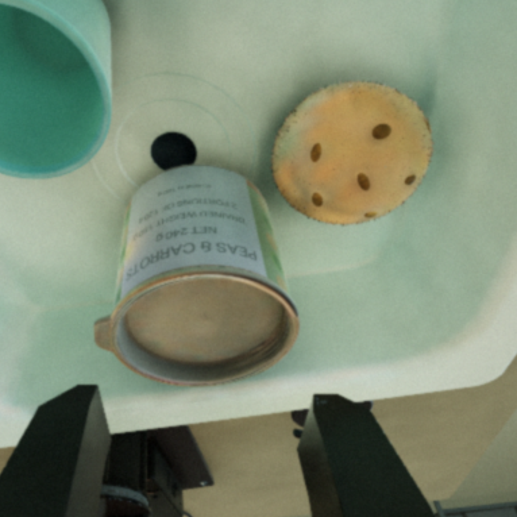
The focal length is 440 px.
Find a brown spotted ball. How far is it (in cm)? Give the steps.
Pixel: (351, 181)
Opposite edges: (313, 219), (390, 86)
Span in pixels = sqrt((390 - 313)**2 + (219 - 86)**2) = 154 px
Actual span ~ 5.0 cm
Depth = focal length * actual span / span in pixels = 440 * 5.0 / 154 = 14.3 cm
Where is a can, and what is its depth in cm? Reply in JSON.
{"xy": [230, 222], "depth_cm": 14.6}
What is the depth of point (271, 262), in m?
0.144
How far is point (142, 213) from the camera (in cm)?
15.9
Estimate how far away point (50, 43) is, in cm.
13.6
